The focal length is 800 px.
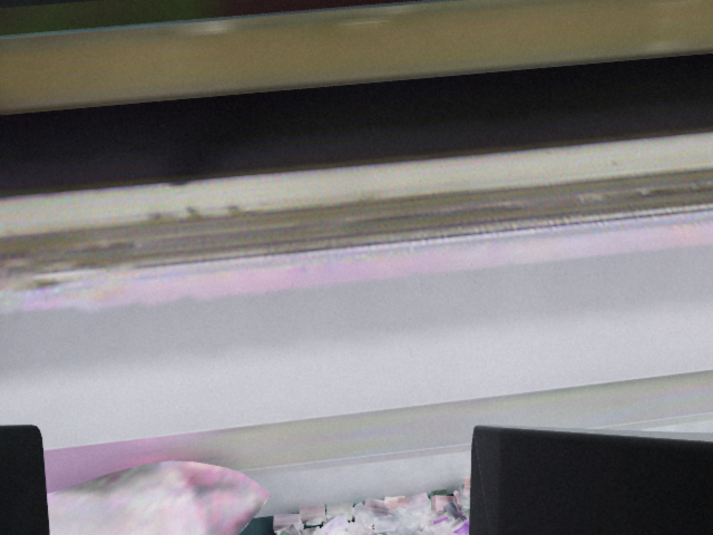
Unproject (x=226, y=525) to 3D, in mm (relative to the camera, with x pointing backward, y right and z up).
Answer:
(-242, -39, -78)

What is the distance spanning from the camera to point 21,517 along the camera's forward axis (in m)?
0.079

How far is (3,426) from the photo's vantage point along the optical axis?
76 mm

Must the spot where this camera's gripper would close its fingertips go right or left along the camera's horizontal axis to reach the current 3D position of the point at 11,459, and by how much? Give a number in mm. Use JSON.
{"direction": "left", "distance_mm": 23}

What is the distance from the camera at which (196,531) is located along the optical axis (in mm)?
240

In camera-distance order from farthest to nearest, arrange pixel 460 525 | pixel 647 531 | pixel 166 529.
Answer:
1. pixel 460 525
2. pixel 166 529
3. pixel 647 531

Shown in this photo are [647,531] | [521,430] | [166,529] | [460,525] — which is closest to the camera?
[647,531]

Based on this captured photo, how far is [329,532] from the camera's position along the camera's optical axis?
0.938 ft

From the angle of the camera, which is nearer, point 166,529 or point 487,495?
point 487,495

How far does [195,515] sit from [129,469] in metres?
0.025

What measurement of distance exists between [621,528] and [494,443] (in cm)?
2.9

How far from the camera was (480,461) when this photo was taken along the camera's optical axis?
78 mm

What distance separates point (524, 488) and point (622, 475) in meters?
0.020

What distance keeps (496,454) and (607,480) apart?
0.088 ft

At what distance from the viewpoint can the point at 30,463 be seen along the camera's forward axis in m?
0.082

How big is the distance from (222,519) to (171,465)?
23 mm

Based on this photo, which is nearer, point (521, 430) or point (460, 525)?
point (521, 430)

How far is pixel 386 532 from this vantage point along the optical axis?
0.287 metres

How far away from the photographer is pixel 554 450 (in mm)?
53

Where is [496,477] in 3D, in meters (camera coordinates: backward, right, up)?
(-0.070, 0.012, -0.018)

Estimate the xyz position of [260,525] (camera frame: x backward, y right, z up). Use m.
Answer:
(-0.293, -0.035, -0.094)

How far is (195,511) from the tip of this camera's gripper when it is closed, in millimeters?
167

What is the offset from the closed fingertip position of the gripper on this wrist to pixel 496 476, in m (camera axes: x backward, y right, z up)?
(0.017, 0.023, 0.005)

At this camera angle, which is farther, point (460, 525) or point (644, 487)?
point (460, 525)

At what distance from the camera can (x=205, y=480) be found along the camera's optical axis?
0.805 ft

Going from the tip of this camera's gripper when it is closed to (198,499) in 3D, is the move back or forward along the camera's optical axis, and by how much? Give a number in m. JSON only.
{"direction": "forward", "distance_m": 0.156}

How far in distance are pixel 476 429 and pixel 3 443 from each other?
4.6cm
